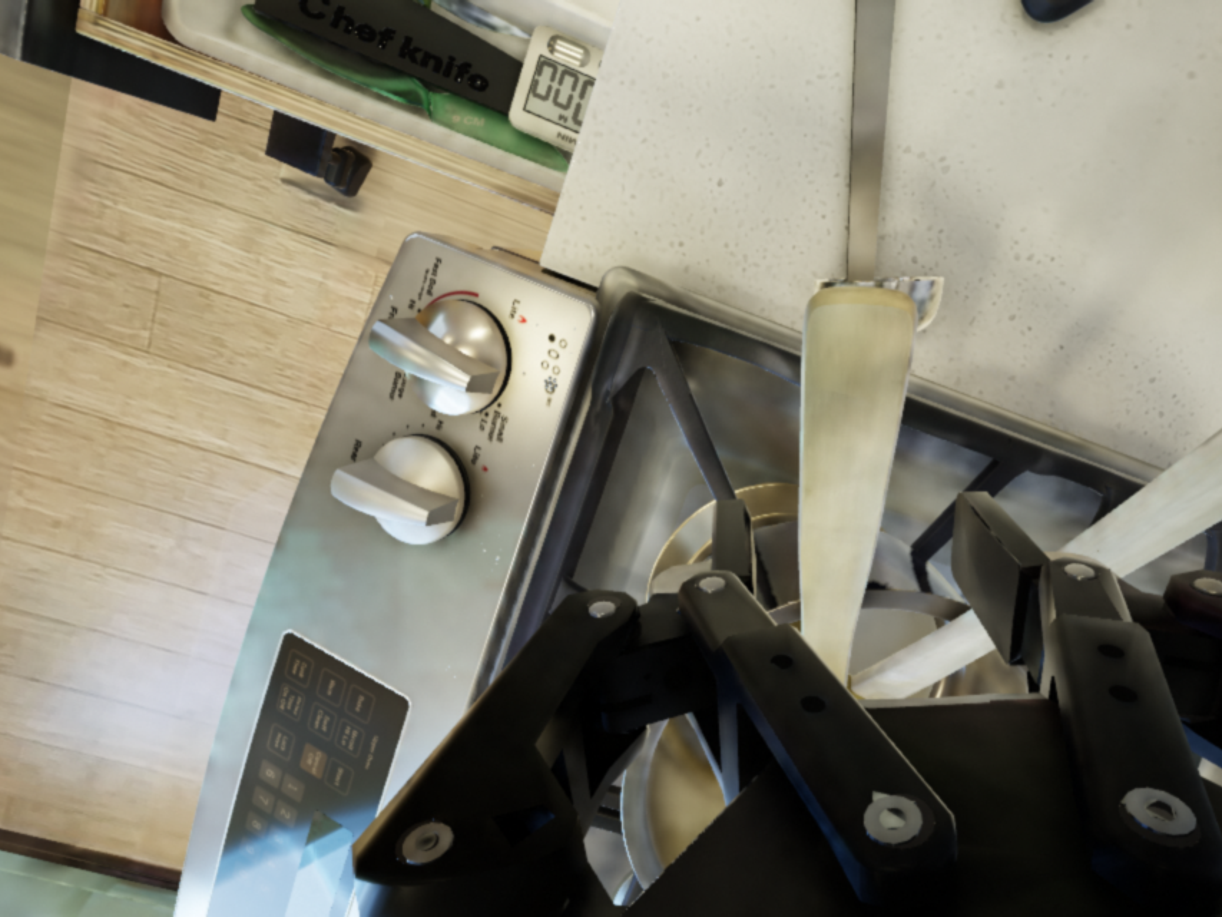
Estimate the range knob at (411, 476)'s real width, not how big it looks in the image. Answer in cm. about 5.3 cm
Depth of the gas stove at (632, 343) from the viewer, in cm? about 31.4 cm
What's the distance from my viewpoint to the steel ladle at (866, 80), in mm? about 330 mm
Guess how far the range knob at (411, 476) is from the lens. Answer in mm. about 338 mm
